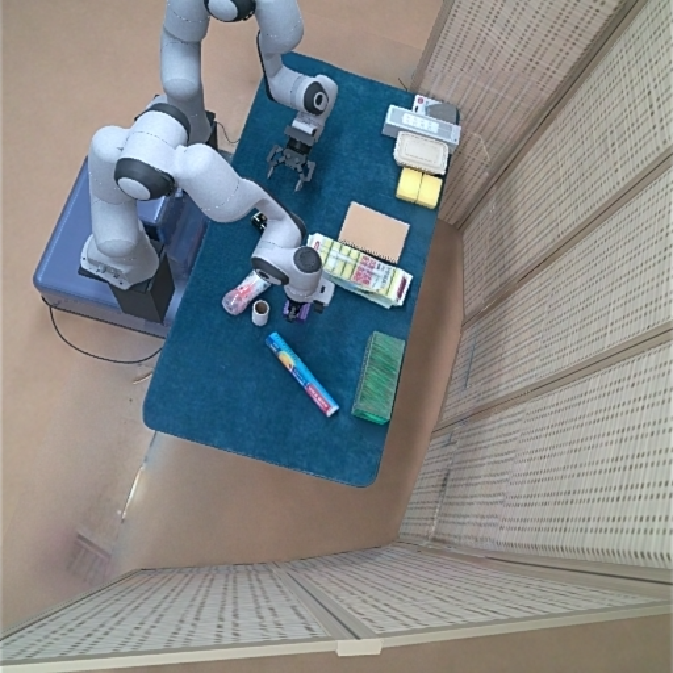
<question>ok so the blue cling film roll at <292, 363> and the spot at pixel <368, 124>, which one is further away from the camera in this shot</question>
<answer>That would be the spot at pixel <368, 124>.</answer>
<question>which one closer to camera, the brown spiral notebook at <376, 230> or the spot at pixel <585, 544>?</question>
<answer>The spot at pixel <585, 544> is closest.</answer>
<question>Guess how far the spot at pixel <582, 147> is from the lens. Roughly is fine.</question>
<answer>The depth is 1.9 m.</answer>
